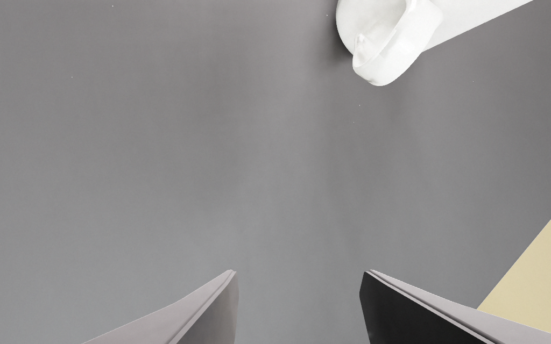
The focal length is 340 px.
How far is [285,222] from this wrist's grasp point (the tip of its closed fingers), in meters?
0.147

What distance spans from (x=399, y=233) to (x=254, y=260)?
4.44 inches

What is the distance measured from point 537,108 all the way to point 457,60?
0.268 ft

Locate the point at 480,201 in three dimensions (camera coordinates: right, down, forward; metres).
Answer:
(0.164, 0.024, 0.276)

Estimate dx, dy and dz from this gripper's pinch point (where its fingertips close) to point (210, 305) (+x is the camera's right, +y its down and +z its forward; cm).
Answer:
(-1.9, -0.8, -3.9)

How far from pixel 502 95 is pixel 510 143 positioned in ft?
0.128

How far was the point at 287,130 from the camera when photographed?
249 millimetres

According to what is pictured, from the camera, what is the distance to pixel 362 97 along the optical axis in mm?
259

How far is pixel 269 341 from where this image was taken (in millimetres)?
248

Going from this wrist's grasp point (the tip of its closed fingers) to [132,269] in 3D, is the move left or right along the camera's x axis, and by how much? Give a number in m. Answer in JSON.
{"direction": "left", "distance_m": 0.104}

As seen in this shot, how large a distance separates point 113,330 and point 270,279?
0.683 ft

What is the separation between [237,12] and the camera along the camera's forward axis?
24.3 centimetres

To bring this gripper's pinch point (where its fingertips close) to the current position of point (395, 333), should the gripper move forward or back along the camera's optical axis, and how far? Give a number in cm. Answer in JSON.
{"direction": "back", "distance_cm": 2.7}

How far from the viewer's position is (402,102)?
0.264 metres

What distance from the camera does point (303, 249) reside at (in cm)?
25.1

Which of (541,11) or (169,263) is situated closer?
(169,263)

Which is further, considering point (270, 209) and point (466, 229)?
point (466, 229)

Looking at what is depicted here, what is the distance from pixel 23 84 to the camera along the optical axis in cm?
22.0

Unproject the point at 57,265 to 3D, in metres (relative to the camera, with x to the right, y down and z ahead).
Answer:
(-0.142, 0.061, 0.224)

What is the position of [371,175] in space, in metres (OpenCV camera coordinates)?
(0.072, 0.003, 0.260)

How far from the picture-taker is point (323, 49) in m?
0.253

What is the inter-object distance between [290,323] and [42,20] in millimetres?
265

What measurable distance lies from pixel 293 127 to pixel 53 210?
6.67 inches

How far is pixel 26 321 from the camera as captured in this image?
0.221 m

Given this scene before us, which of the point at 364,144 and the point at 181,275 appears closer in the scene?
the point at 181,275
